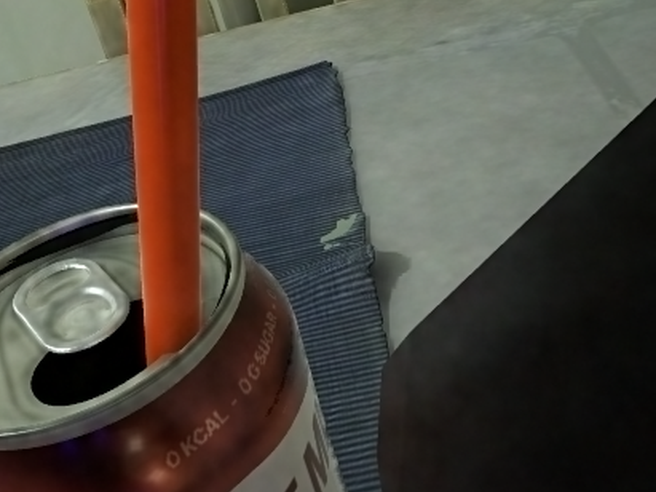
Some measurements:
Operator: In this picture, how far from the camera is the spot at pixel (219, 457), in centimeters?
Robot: About 11.2 centimeters.
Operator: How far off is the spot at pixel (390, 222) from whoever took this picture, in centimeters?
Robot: 34.5 centimeters or so.
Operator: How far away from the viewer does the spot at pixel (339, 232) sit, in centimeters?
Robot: Around 34.3 centimeters.
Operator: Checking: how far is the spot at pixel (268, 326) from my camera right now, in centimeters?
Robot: About 12.5 centimeters.
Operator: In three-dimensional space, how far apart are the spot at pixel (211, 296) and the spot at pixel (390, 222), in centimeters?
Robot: Around 22.5 centimeters, point to point.
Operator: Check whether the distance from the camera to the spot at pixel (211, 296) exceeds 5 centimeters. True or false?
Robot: True.
